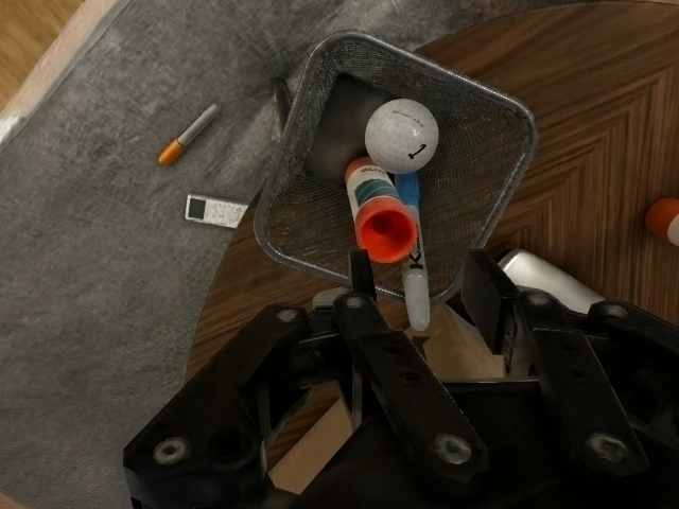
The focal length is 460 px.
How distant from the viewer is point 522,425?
8.8cm

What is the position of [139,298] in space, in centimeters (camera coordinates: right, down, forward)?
(-38.2, 8.4, 87.2)

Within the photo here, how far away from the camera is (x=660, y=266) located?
343 mm

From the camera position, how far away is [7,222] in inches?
32.62

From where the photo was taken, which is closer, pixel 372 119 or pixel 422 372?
pixel 422 372

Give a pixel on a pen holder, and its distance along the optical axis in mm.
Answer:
(346, 145), 292 mm

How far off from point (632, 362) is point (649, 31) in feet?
0.80

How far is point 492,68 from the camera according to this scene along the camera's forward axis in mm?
278

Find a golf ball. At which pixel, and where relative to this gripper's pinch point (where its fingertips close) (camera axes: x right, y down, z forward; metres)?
(392,130), offset (0.000, -0.074, 0.075)

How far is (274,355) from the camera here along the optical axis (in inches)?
4.25

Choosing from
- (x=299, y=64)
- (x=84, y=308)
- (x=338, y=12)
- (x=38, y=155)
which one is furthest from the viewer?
(x=84, y=308)

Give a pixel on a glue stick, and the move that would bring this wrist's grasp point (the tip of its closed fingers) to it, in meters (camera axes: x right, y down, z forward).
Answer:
(373, 204), offset (-0.013, -0.029, 0.034)

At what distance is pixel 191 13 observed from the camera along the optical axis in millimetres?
683

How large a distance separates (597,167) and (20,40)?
1317 mm

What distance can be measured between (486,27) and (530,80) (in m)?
0.04

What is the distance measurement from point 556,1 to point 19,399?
1273mm

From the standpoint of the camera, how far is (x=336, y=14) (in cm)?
67.8

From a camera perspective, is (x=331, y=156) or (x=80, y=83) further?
(x=80, y=83)

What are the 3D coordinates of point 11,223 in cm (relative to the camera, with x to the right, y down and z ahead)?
(-59.5, -5.7, 82.9)

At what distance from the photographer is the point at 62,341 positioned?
0.92 metres
